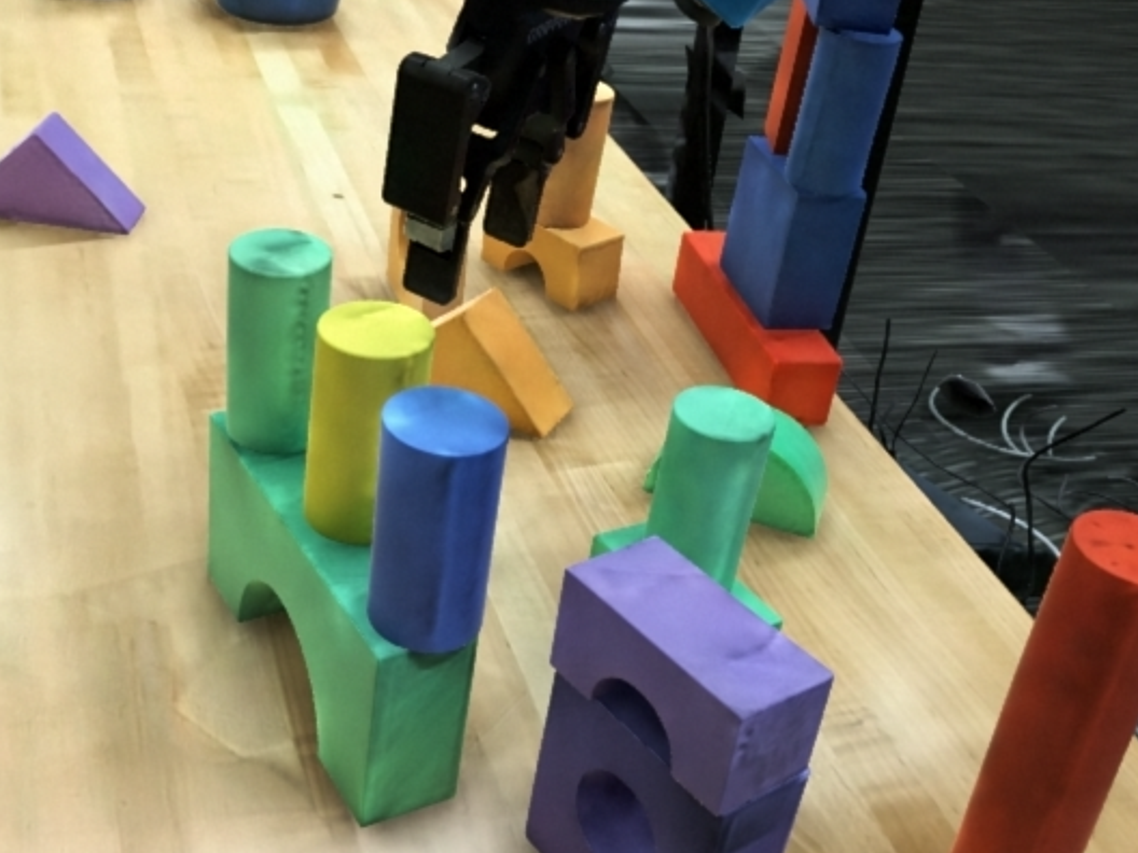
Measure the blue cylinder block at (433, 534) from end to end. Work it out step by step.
Real size ≈ 8.3 cm
Edges: (422, 652), (448, 387)
Size in the image = sqrt((448 - 422)^2 + (652 - 387)^2) = 266 px
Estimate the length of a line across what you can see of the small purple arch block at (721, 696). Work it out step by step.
Real size ≈ 8.9 cm
Edges: (576, 564), (803, 771)
Size in the image = sqrt((803 - 576)^2 + (771 - 564)^2) = 307 px
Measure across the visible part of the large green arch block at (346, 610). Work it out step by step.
Real size ≈ 14.4 cm
Edges: (251, 450), (456, 794)
Size in the image = sqrt((456 - 251)^2 + (794 - 450)^2) = 400 px
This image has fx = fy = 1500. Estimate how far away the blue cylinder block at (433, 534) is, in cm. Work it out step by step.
Depth = focal length * real size / size in the image = 1500 * 8.3 / 266 = 46.8 cm
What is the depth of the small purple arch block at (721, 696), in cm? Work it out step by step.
Depth = focal length * real size / size in the image = 1500 * 8.9 / 307 = 43.5 cm
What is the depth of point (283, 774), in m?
0.52
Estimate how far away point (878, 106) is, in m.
0.71
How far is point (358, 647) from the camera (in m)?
0.48
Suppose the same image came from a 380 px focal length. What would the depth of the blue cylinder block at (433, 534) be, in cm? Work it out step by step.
Depth = focal length * real size / size in the image = 380 * 8.3 / 266 = 11.9 cm
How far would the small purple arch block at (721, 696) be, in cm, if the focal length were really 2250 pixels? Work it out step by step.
Depth = focal length * real size / size in the image = 2250 * 8.9 / 307 = 65.2 cm
